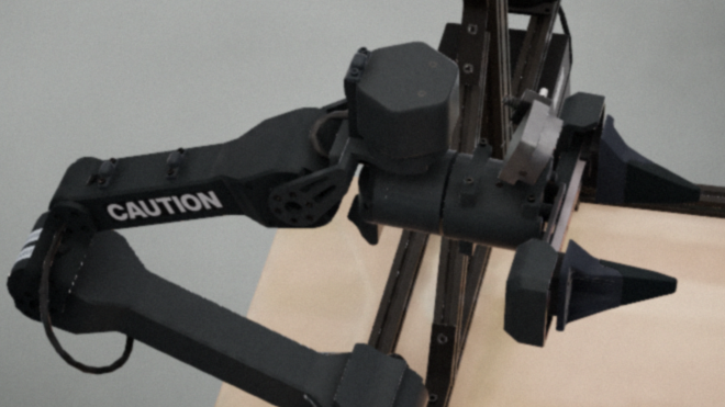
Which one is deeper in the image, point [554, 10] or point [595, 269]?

point [554, 10]

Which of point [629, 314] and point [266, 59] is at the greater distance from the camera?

point [266, 59]

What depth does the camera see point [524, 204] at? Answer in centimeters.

153 cm

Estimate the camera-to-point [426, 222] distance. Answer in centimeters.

156 cm

